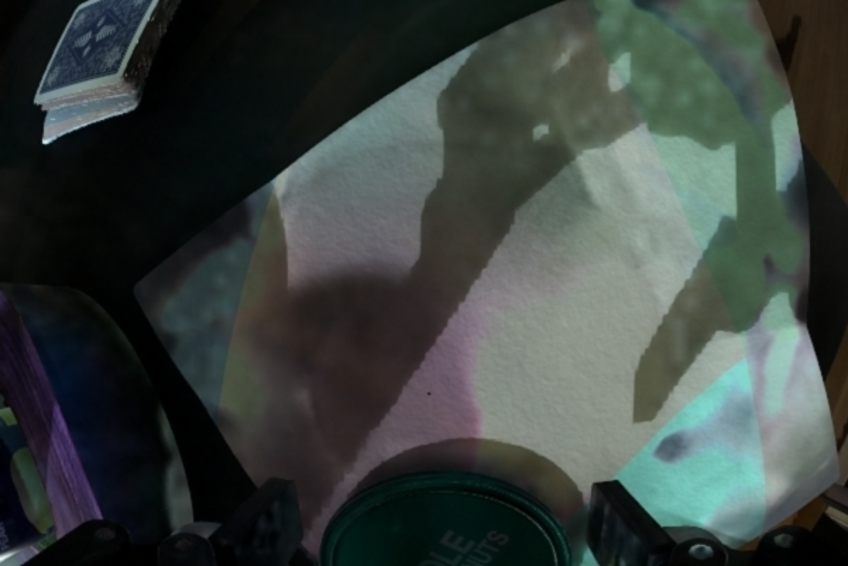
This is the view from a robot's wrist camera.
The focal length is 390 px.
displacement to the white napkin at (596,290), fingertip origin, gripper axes right: 1.8 inches, up: 2.5 inches, forward: 0.2 inches
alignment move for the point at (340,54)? left: 1.5 inches, up: 5.8 inches
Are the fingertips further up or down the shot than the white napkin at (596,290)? down
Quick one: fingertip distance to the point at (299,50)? roughly 6.4 inches
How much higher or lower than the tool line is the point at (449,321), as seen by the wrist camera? up: 2.2 inches
